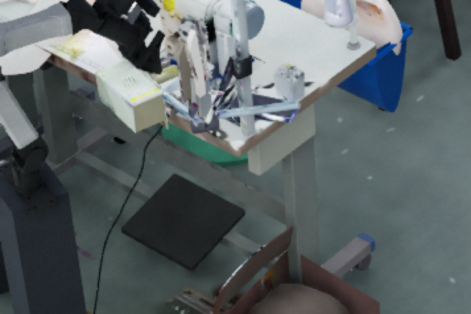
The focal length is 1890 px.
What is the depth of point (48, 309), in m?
4.54
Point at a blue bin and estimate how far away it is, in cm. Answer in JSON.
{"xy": [380, 86], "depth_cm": 493.0}
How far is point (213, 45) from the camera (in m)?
4.66
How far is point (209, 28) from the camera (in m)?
4.62
